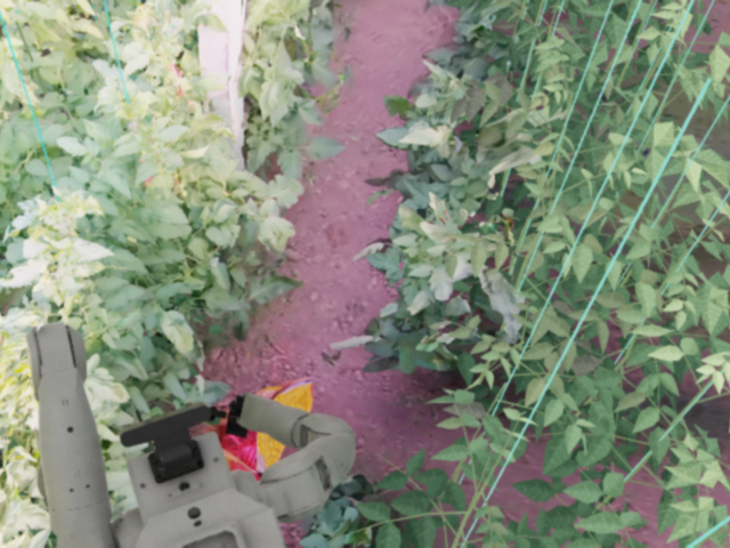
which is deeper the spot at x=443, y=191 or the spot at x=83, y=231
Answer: the spot at x=443, y=191
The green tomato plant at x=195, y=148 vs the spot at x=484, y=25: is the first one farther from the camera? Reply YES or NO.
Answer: NO
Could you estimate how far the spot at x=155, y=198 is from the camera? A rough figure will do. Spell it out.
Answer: seven feet
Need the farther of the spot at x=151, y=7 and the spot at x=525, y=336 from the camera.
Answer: the spot at x=525, y=336
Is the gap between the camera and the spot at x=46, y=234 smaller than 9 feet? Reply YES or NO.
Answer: YES
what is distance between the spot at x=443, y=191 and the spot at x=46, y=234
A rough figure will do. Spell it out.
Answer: five feet
